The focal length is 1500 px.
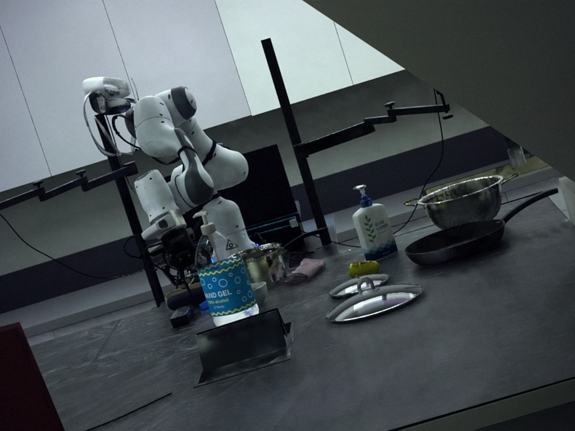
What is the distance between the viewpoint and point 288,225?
506.6 cm

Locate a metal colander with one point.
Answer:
[478, 206]

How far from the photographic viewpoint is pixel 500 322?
3.090m

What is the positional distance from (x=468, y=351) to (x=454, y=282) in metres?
0.633

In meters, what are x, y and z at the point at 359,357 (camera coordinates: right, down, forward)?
(0.151, 0.299, 3.166)

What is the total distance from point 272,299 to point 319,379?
3.207ft

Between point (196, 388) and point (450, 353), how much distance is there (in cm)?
65.2

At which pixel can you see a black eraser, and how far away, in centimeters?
(179, 319), 406.5 centimeters

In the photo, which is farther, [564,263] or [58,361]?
[58,361]

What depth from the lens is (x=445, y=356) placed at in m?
2.965

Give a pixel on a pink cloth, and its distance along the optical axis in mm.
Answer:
(302, 271), 4151 mm

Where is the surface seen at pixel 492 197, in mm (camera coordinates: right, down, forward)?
(555, -49, 4064)

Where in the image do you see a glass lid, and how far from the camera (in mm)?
(350, 310), 3512 mm

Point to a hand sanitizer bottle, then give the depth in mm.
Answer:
[228,296], 3822 mm

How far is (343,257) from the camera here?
4.320 meters

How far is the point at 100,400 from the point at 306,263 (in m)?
0.929

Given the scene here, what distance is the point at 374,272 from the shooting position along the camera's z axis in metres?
3.953

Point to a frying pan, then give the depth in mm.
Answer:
(458, 238), 4014 mm

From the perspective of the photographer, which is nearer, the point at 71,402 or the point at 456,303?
the point at 456,303

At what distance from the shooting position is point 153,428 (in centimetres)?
311.4

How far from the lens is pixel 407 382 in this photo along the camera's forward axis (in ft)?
9.412

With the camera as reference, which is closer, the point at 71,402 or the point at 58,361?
the point at 71,402

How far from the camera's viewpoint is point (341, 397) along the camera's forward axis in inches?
114.61
